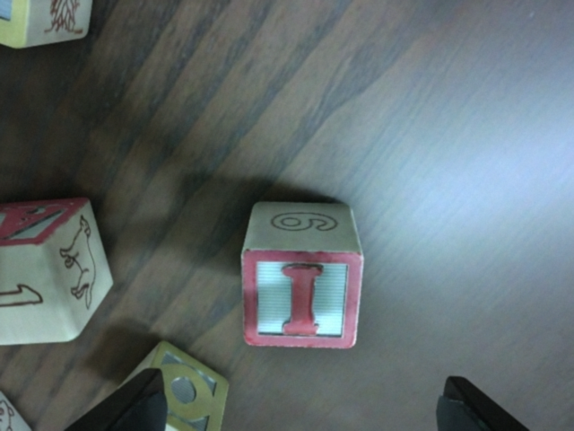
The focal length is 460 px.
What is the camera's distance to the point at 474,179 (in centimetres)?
13.5

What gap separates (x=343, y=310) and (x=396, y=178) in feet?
0.140

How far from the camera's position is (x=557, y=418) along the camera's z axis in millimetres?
173

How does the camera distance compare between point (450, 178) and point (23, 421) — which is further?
point (23, 421)

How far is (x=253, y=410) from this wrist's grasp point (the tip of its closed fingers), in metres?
0.090

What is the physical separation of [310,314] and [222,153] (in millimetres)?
52

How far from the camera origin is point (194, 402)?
5.90 inches

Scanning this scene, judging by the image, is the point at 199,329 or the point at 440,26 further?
the point at 199,329

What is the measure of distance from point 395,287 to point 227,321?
5.8cm

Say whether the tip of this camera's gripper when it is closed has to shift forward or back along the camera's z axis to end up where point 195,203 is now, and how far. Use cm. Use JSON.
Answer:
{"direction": "forward", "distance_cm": 4.5}

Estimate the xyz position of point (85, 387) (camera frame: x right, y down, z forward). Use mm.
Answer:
(-75, 64, 173)

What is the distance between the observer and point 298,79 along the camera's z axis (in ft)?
0.408

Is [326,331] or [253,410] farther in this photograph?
[253,410]

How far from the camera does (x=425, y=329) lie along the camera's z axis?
0.158m

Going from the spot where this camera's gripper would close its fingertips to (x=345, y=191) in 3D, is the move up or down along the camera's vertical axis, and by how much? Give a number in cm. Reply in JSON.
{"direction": "up", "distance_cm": 4.4}

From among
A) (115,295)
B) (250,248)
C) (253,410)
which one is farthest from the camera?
(253,410)

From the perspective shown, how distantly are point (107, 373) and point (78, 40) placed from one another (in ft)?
0.378

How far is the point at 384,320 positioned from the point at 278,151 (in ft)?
0.225

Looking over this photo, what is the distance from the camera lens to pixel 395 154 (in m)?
0.132

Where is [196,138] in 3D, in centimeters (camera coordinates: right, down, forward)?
(-2.6, -2.2, 13.2)

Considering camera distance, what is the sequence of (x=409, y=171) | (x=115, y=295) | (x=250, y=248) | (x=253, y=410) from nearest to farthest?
1. (x=250, y=248)
2. (x=409, y=171)
3. (x=115, y=295)
4. (x=253, y=410)

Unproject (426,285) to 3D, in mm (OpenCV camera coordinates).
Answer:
(45, 23, 150)

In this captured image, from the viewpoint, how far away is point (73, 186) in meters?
0.139

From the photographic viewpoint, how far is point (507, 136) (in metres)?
0.129

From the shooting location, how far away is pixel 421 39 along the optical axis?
119mm

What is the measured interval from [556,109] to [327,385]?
0.382ft

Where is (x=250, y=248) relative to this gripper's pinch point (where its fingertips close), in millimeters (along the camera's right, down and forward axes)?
(-12, -29, 17)
